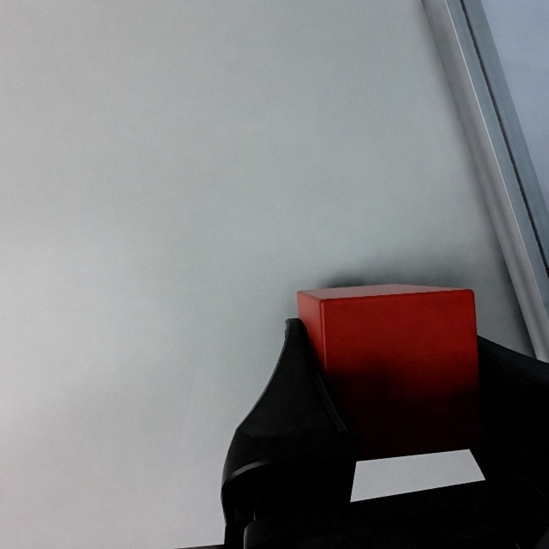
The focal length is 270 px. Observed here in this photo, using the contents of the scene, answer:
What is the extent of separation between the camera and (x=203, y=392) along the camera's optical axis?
14.5 cm

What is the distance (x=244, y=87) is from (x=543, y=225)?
17.2 cm

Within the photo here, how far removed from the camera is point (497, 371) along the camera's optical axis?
0.262ft

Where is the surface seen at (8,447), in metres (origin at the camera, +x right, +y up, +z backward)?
(-0.136, -0.088, -0.139)

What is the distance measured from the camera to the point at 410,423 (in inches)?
3.26

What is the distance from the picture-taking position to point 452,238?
0.15 m

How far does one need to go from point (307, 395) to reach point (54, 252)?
147mm

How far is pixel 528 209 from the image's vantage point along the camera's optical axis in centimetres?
14.2

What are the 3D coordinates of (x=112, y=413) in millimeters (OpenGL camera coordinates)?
(-84, -72, -142)

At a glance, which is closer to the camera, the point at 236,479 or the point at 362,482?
the point at 236,479

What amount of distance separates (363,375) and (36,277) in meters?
0.16

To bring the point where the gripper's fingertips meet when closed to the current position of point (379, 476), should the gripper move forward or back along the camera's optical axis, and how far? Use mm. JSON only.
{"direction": "forward", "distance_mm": 29}

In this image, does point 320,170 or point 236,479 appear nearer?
point 236,479

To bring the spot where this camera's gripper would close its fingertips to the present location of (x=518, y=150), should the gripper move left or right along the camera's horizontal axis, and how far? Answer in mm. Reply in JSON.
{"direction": "right", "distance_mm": 89}

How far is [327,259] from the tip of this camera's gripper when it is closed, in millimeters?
43

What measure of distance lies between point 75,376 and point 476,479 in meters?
0.23

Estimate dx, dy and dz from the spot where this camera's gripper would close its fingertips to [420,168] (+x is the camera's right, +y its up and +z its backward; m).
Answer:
(0.045, 0.085, -0.029)

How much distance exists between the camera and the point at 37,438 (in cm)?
14.0

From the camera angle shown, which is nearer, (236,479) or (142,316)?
(236,479)

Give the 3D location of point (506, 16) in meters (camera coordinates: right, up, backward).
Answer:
(0.119, 0.132, -0.140)

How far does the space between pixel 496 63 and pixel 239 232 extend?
0.515 ft

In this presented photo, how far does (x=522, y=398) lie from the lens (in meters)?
0.07

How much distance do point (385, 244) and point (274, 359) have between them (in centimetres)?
8.8

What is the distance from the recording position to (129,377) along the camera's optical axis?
143mm

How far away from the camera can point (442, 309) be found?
0.08m
